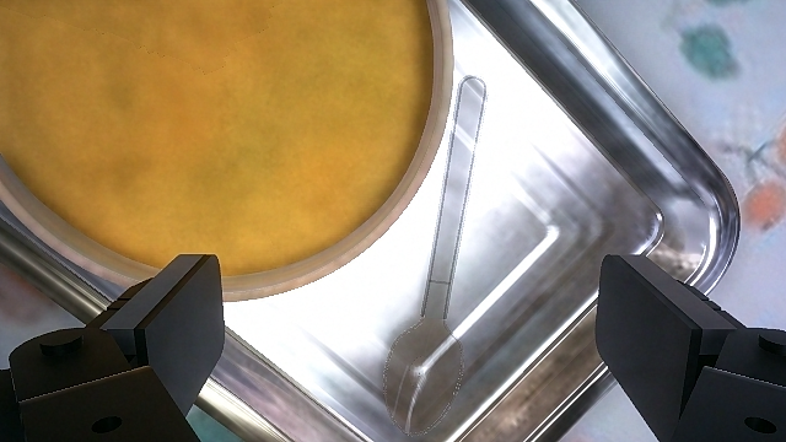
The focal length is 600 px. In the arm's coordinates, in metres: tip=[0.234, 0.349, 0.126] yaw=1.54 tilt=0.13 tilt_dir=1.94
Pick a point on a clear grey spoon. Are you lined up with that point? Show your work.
Clear grey spoon: pixel (436, 345)
Spot straight below the gripper: (372, 212)
Gap right in the picture ≈ 0.024 m
Gap up in the picture ≈ -0.050 m
Picture right, in the arm's axes = (cos(yaw), sin(yaw)) = (cos(1.54), sin(1.54)) = (0.031, 1.000)
Picture up, in the arm's axes = (-sin(yaw), cos(yaw)) = (-1.000, 0.031)
Move = gap right × picture right + gap up × picture up = 0.024 × (0.031, 1.000) + (-0.050) × (-1.000, 0.031) = (0.051, 0.022) m
Target = tip + move = (0.234, 0.349) + (0.051, 0.022) = (0.285, 0.371) m
Distance to move = √(0.051² + 0.022²) = 0.056 m
Lined up (within 0.02 m)? 0.056 ≥ 0.02, so no
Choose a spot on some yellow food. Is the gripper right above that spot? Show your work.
Yellow food: pixel (353, 65)
Spot straight below the gripper: (372, 212)
Gap right in the picture ≈ -0.009 m
Gap up in the picture ≈ 0.049 m
Picture right, in the arm's axes = (cos(yaw), sin(yaw)) = (cos(1.54), sin(1.54)) = (0.031, 1.000)
Picture up, in the arm's axes = (-sin(yaw), cos(yaw)) = (-1.000, 0.031)
Move = gap right × picture right + gap up × picture up = -0.009 × (0.031, 1.000) + 0.049 × (-1.000, 0.031) = (-0.049, -0.007) m
Target = tip + move = (0.234, 0.349) + (-0.049, -0.007) = (0.185, 0.342) m
Distance to move = √((-0.049)² + (-0.007)²) = 0.049 m
Lined up (within 0.02 m)? 0.049 ≥ 0.02, so no
